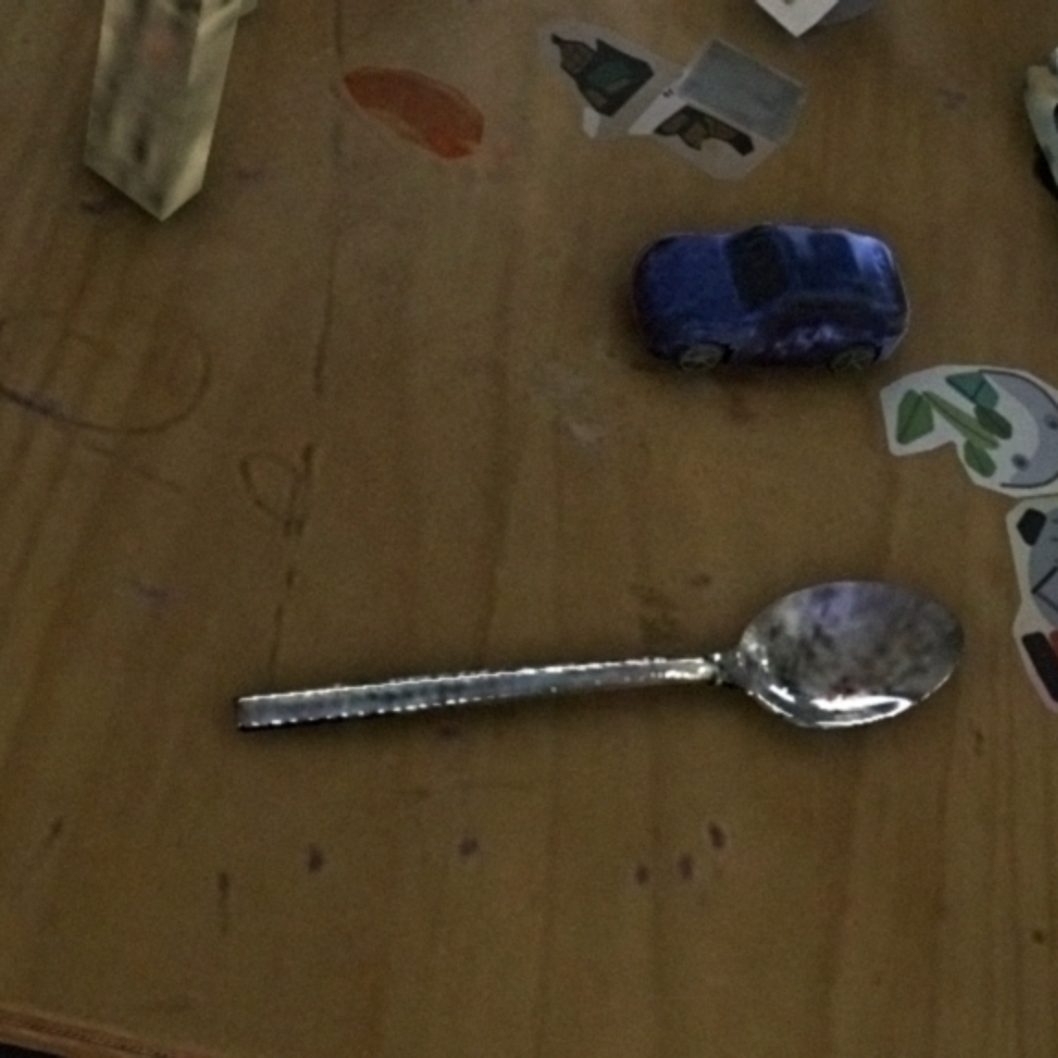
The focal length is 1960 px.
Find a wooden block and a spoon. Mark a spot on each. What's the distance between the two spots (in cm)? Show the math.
Wooden block: pixel (175, 72), depth ≈ 42.7 cm
Spoon: pixel (845, 682), depth ≈ 44.4 cm
Difference across the image ≈ 20.1 cm
Depth difference = 44.4 - 42.7 = 1.7 cm
Total distance = √(difference across the image² + depth difference²) = √(20.1² + 1.7²) = 20.2 cm
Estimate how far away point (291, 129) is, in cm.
49.3
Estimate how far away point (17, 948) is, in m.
0.373
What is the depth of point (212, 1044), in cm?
37.3
